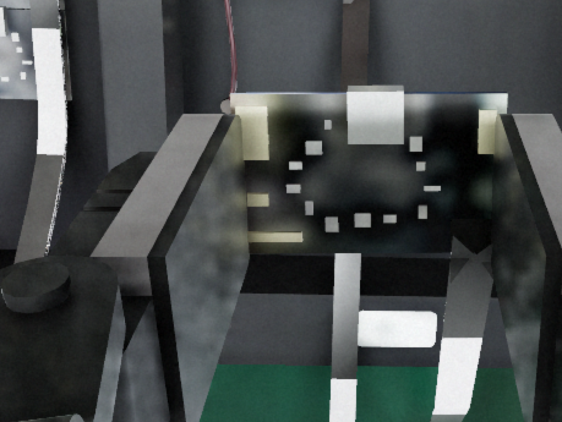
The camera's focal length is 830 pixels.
Input: Is the camera closer to point (x=56, y=10) than to the black cabled circuit board at pixel (x=381, y=143)? True or false?
Output: false
Input: Of point (x=176, y=206) and point (x=278, y=350), which one is farther from the camera?
Output: point (x=278, y=350)
Input: I'd like to know the distance between point (x=278, y=350) and the black cabled circuit board at pixel (x=381, y=143). Report lengths in meters. Digits only.
Output: 0.119
Input: How far back from the lens is point (x=300, y=246)? Report lengths in meters. Digits only.
Output: 0.114
Input: I'd like the distance from the camera to point (x=6, y=28). Report lengths in meters. Digits only.
Output: 0.205
Input: What's the spatial distance between point (x=176, y=206) and point (x=75, y=177)? Report lengths in meters. Digits only.
Output: 0.146
Input: Tell me the distance from the camera to point (x=75, y=177). Report lengths in meters. Digits only.
Output: 0.223
Input: At what distance from the camera does point (x=281, y=74) appear? Report lengths in meters. Digits only.
Output: 0.207
